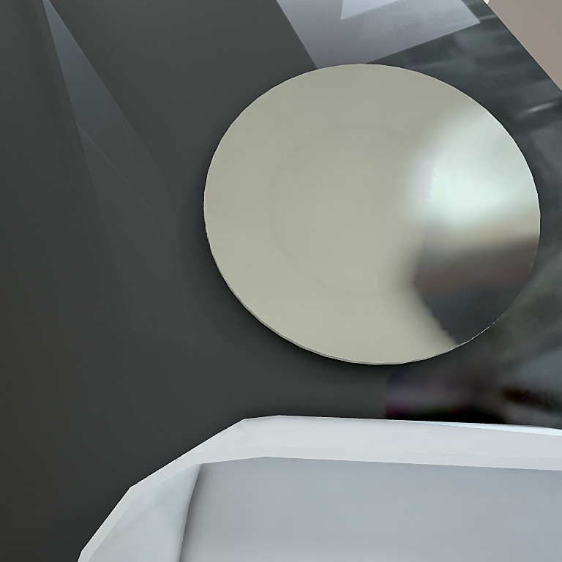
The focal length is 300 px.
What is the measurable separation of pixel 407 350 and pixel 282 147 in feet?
0.518

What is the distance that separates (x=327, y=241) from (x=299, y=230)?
20 mm

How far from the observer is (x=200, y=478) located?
0.165 m

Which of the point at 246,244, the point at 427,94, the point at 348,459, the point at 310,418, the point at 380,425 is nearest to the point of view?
the point at 348,459

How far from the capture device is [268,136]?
213mm

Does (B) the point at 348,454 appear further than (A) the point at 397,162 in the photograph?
No

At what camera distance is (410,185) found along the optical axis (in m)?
0.206

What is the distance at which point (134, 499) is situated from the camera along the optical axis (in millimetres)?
87

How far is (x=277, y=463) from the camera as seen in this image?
0.165 metres

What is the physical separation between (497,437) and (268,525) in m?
0.120

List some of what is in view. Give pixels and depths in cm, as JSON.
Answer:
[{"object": "shiny round plate", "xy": [404, 270], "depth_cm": 19.0}]

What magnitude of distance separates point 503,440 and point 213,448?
0.106m

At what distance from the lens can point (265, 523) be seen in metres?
0.158

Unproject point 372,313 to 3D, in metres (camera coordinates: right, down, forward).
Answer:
(0.055, 0.019, 0.180)

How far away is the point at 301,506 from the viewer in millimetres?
160

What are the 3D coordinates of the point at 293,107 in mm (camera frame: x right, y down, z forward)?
(9, -124, 216)

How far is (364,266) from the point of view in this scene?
192 mm

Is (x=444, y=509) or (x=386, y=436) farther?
(x=444, y=509)
